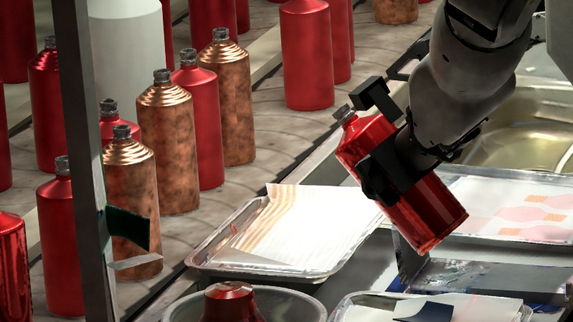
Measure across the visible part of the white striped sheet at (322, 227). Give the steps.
Actual span: about 17.4 cm
Opposite edges: (248, 224), (369, 229)
Apparent span = sqrt((369 - 248)^2 + (229 - 224)^2) = 121 px
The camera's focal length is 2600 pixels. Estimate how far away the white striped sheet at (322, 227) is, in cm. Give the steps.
Depth = focal length * actual span / apparent span = 2600 * 17.4 / 121 = 373.9 cm
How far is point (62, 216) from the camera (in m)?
3.27
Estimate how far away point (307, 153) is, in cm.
388.5
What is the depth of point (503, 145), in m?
4.19
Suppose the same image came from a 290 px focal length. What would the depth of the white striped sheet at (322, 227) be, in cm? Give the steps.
Depth = focal length * actual span / apparent span = 290 * 17.4 / 121 = 41.7 cm
